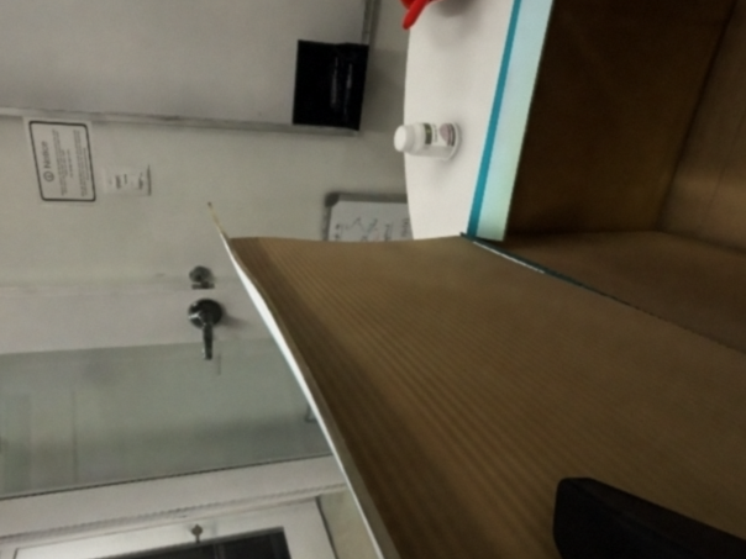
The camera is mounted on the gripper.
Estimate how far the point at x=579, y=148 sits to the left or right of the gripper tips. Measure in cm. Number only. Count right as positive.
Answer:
+17
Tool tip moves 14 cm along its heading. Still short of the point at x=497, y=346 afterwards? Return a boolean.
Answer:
False
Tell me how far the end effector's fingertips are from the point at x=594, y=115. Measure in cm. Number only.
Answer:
32
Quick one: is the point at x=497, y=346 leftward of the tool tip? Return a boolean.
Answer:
False
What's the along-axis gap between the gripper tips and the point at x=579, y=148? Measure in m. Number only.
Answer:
0.24
